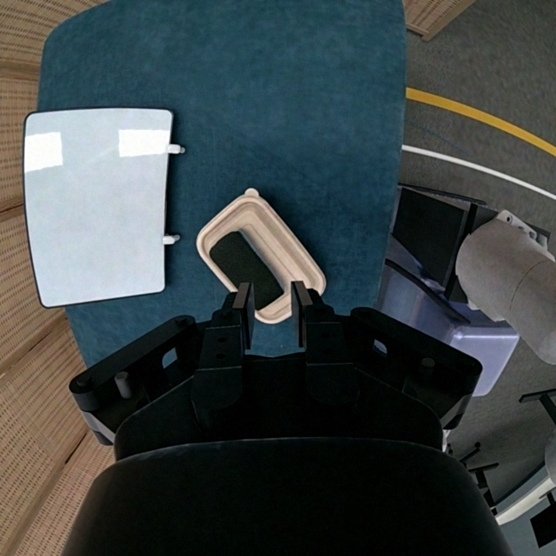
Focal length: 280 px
- the white board located at column 118, row 189 observed depth (m): 0.341
- point column 114, row 117 → the white board located at column 118, row 189 length (m): 0.105
- the black eraser located at column 226, row 256 depth estimate (m): 0.360
- closer: point column 478, row 320 or point column 385, row 339: point column 385, row 339
- proximity winner point column 342, row 334 vs point column 114, row 117: point column 342, row 334
- less depth (point column 72, row 138 vs point column 50, row 260): point column 72, row 138
